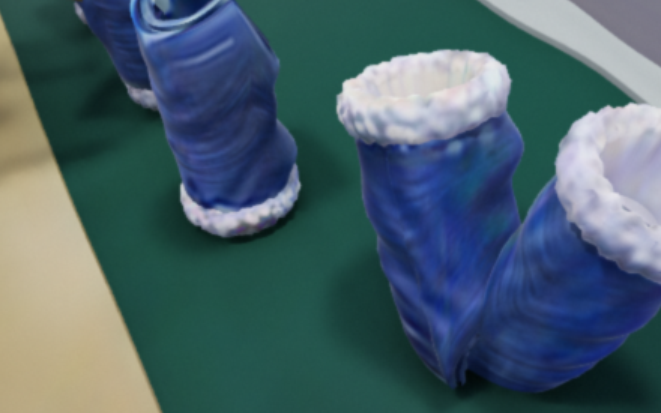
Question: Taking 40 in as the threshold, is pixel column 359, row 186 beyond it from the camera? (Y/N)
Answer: N.

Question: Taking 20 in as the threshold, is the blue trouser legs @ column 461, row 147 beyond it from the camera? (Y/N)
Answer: N.

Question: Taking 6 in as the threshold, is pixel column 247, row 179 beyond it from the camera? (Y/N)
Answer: Y.

